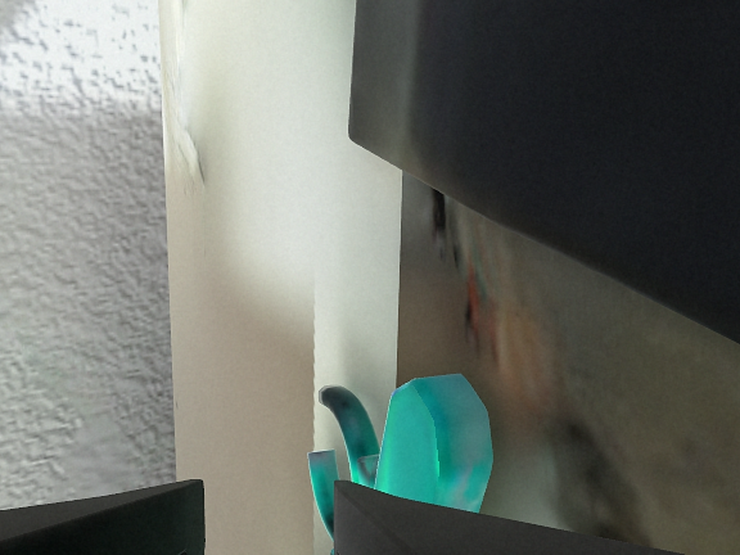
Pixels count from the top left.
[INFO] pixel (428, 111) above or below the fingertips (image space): above
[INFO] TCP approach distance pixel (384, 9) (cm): 2
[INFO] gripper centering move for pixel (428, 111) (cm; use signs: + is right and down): 3, -7
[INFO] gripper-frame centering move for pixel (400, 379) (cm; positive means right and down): 3, -2
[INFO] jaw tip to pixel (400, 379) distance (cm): 4
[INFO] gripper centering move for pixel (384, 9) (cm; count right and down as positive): 2, -9
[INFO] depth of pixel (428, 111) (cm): 11
